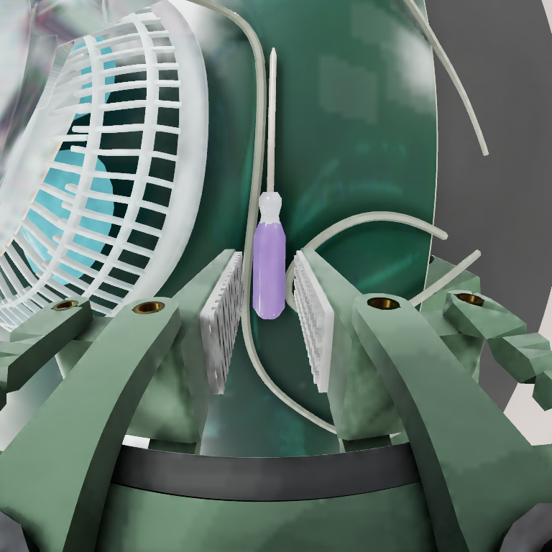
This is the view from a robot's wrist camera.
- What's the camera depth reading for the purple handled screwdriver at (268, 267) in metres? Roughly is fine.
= 0.13
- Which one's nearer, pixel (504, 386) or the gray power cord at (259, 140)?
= gray power cord at (259, 140)
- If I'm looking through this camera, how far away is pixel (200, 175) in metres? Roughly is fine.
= 0.11
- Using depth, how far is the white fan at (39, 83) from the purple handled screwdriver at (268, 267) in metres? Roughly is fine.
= 0.12
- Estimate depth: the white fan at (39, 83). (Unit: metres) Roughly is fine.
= 0.05
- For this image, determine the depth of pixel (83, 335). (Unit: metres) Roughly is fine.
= 0.05
